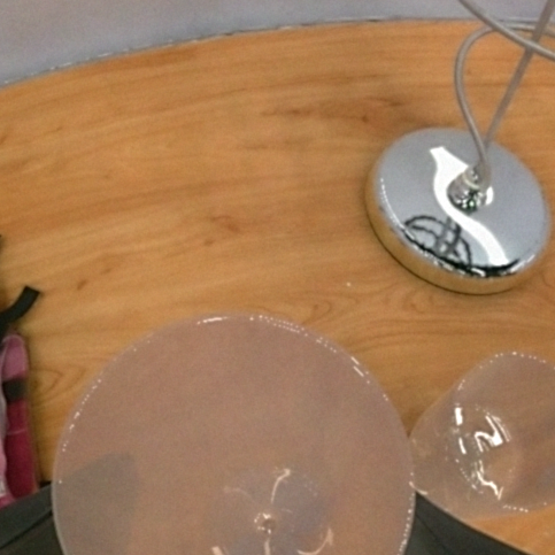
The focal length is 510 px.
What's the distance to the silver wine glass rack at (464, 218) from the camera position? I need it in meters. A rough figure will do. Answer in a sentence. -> The photo places the silver wine glass rack at (464, 218) at a depth of 0.34 m.
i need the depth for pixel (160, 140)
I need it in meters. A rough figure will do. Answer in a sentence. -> Pixel (160, 140) is at a depth of 0.41 m.
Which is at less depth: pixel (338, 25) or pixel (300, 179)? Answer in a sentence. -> Looking at pixel (338, 25) and pixel (300, 179), the camera sits closer to pixel (300, 179).
